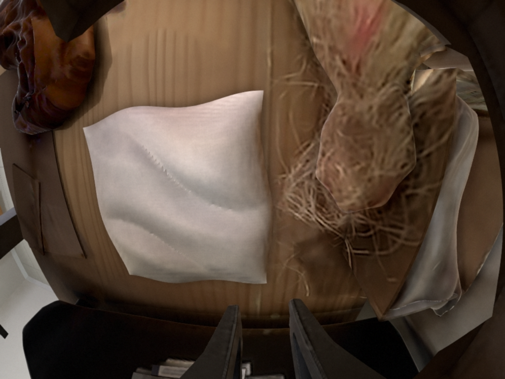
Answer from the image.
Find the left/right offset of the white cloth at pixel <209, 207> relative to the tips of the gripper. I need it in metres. 0.032 left
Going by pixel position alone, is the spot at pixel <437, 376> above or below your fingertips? below
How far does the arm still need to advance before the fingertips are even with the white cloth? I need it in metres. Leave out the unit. 0.064
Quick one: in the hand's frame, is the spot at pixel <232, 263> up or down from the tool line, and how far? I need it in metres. 0.025 down
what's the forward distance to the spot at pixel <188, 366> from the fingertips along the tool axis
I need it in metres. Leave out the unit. 0.006
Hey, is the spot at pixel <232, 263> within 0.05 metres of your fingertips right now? no
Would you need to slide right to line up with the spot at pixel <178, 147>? no
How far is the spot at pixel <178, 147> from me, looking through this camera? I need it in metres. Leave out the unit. 0.126
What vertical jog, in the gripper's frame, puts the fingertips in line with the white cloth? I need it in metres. 0.022 up
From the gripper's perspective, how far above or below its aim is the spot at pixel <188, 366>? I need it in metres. 0.093 down
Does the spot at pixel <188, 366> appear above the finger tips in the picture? no
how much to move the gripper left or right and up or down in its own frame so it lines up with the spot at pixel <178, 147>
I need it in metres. 0.049 left / 0.063 up
